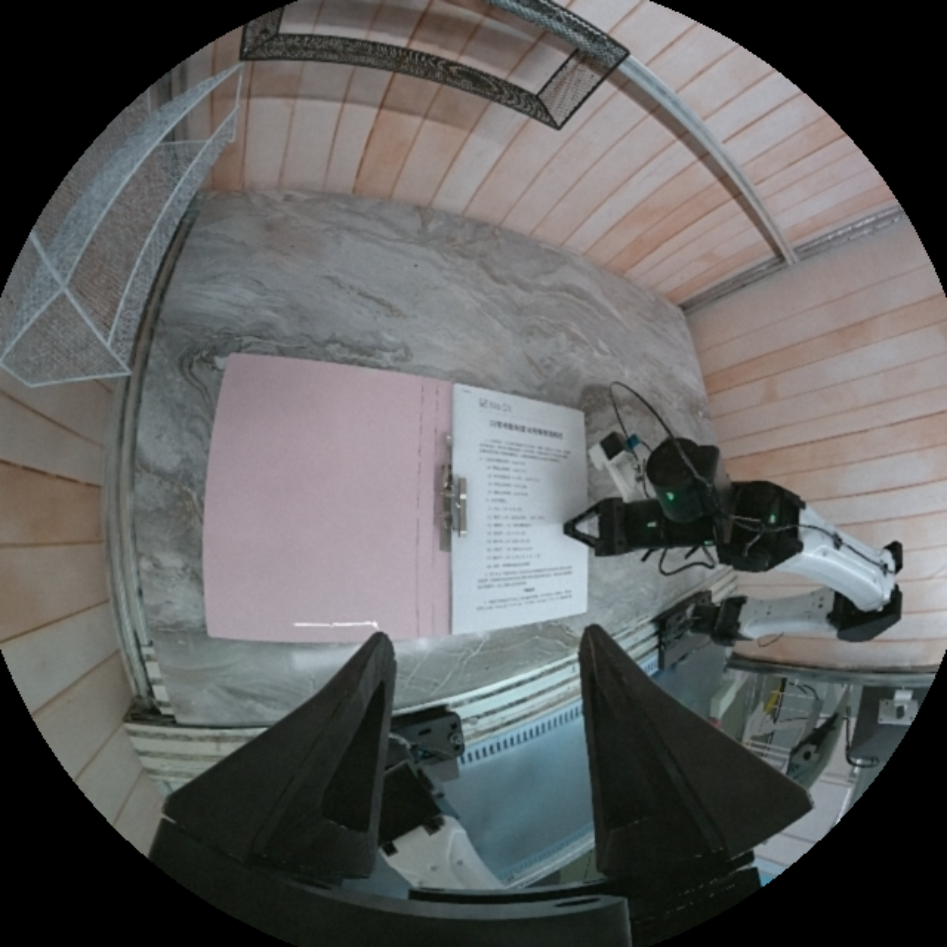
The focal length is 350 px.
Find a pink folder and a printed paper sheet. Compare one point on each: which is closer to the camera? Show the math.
Pink folder: pixel (292, 546), depth ≈ 31.1 cm
Printed paper sheet: pixel (505, 539), depth ≈ 41.4 cm
Compare the depths: 31.1 < 41.4
Closer to the camera: pink folder
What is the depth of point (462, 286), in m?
0.450
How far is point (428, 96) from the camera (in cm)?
26.3
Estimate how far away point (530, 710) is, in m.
0.406
